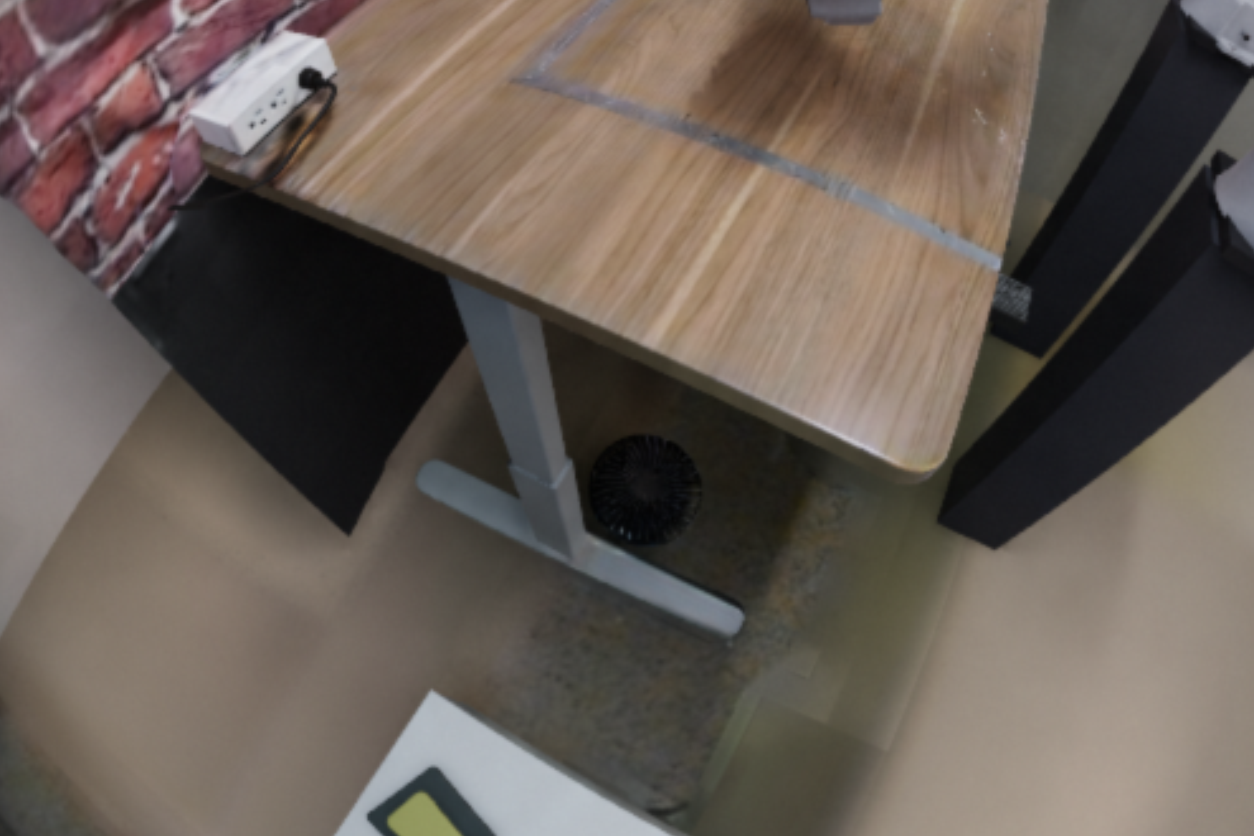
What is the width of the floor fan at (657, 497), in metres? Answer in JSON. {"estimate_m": 0.205}
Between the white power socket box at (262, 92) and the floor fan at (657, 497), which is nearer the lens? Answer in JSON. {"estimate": "white power socket box"}
